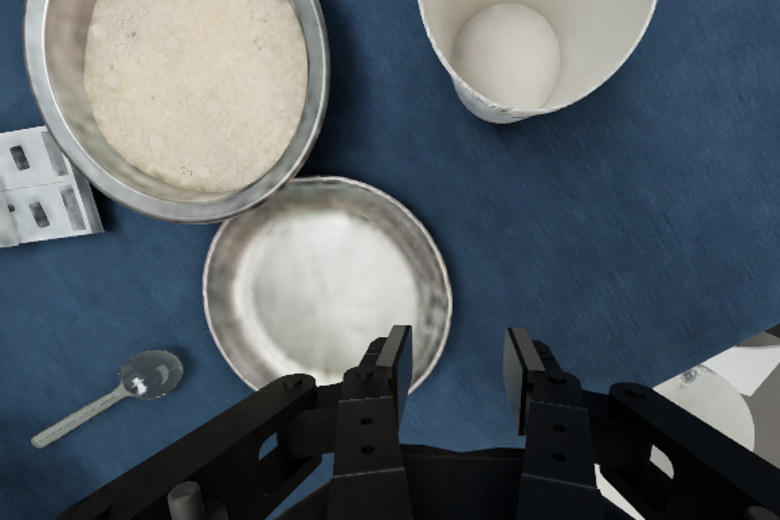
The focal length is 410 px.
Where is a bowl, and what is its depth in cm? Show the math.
Pixel: (140, 19)
Endpoints: (32, 96), (328, 96)
Size in the image = 328 - 32 = 296 px
True size ≈ 13.4 cm
Depth = focal length × true size / size in the image = 410 × 13.4 / 296 = 18.6 cm
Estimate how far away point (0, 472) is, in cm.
28.6
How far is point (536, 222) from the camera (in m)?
0.223
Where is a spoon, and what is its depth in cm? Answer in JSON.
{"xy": [145, 376], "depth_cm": 25.9}
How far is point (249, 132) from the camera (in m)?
0.197
